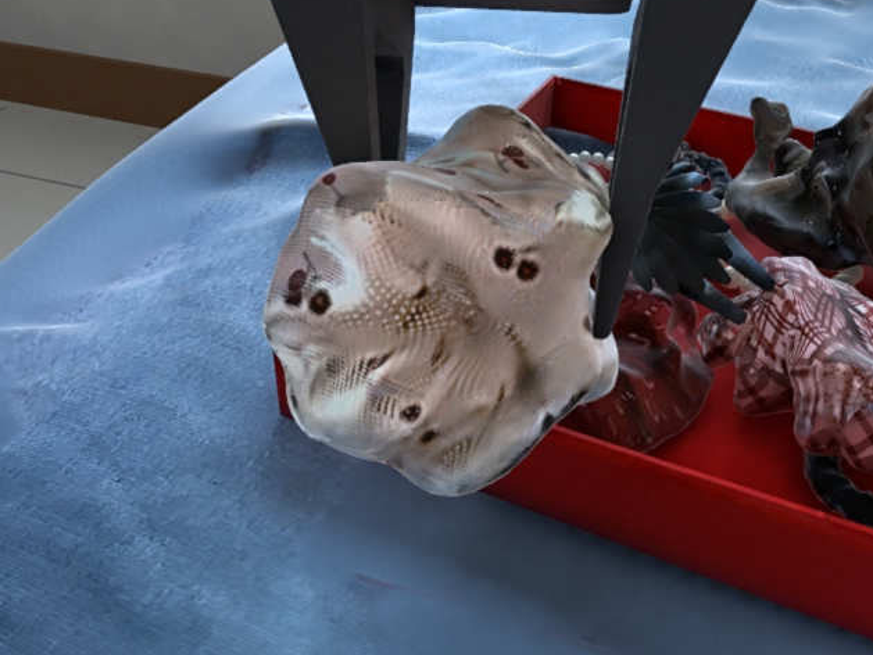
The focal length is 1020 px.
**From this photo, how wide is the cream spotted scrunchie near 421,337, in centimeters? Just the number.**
6.6

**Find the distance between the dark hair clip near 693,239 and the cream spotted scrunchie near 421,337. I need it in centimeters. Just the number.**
16.6

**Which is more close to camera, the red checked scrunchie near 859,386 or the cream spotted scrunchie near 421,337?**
cream spotted scrunchie

